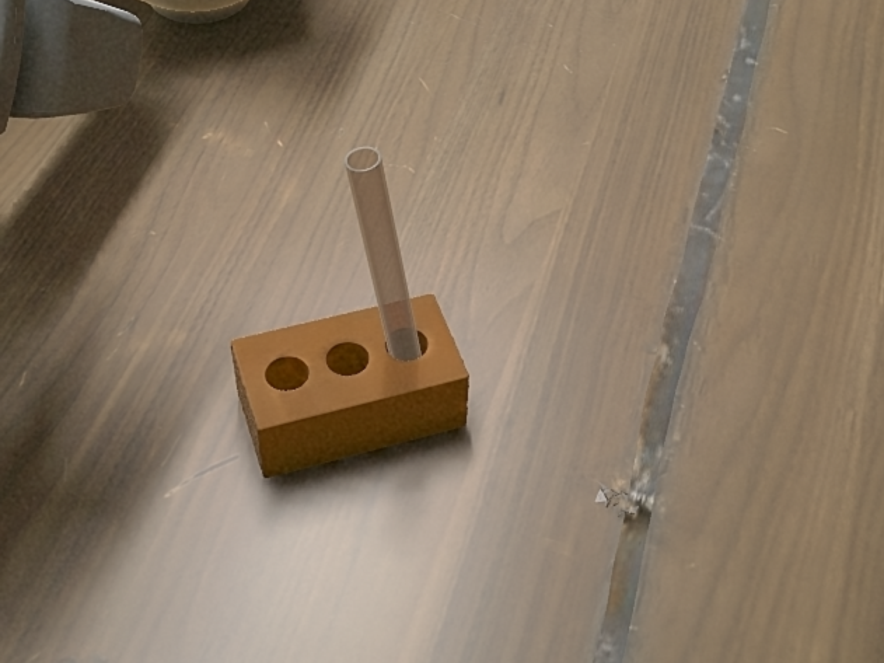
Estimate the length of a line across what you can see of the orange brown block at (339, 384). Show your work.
True span ≈ 10.2 cm
Opposite edges: (242, 410), (459, 353)
Apparent span = √((459 - 242)² + (410 - 353)²) = 224 px
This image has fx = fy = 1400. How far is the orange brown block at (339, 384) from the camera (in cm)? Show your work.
Distance from the camera = focal length × true span / apparent span = 1400 × 10.2 / 224 = 63.7 cm
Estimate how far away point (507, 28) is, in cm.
87.3
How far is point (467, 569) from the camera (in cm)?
61.9
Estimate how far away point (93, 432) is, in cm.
65.3
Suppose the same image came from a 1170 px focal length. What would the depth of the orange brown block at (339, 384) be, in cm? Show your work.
Distance from the camera = focal length × true span / apparent span = 1170 × 10.2 / 224 = 53.3 cm
